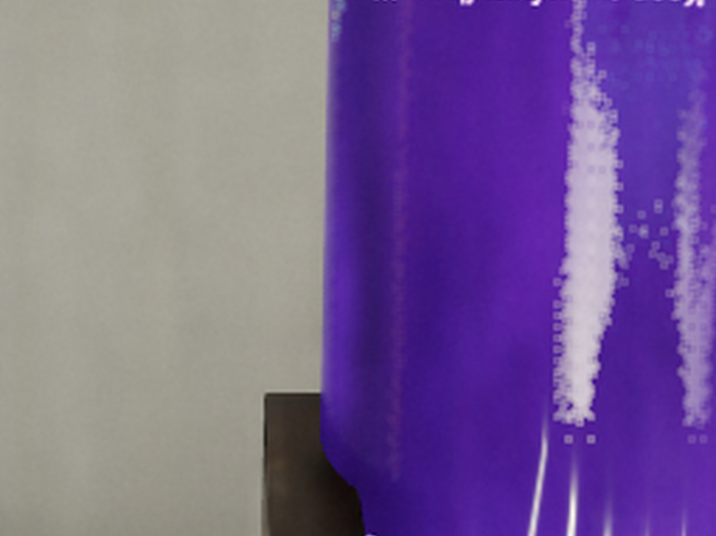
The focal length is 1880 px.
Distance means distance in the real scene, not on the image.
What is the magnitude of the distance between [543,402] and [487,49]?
2.6 cm

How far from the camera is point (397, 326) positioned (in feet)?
0.464

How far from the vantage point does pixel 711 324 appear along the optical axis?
13.4cm

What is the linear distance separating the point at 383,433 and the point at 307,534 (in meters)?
0.010

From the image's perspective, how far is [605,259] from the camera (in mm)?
133

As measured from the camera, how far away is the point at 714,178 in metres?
0.132

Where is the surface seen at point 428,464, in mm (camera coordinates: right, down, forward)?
(5, 15, 141)

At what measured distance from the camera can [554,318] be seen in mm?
134

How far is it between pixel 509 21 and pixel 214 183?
1.041 feet

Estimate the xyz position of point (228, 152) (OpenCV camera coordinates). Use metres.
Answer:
(-0.031, -0.027, 0.446)

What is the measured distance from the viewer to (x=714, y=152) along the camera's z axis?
0.132 meters

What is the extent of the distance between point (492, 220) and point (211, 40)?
314 millimetres

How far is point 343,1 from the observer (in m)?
0.145

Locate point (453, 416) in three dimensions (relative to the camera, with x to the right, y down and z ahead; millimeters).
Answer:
(7, 11, 139)

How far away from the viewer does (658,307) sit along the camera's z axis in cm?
13.3

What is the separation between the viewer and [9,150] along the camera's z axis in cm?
44.2
